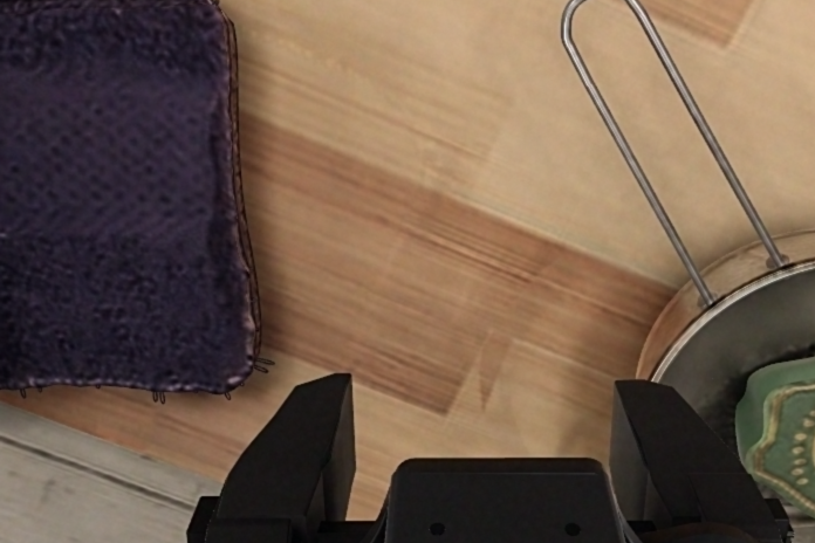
fingertip-to-spot at (22, 116) distance: 12.6 centimeters
gripper-frame in-plane end effector move to the spot at (234, 166): 5.8 centimeters to the left, 4.0 centimeters up
horizontal and vertical end effector correction for the spot at (166, 297): 7.7 centimeters to the left, 0.8 centimeters up
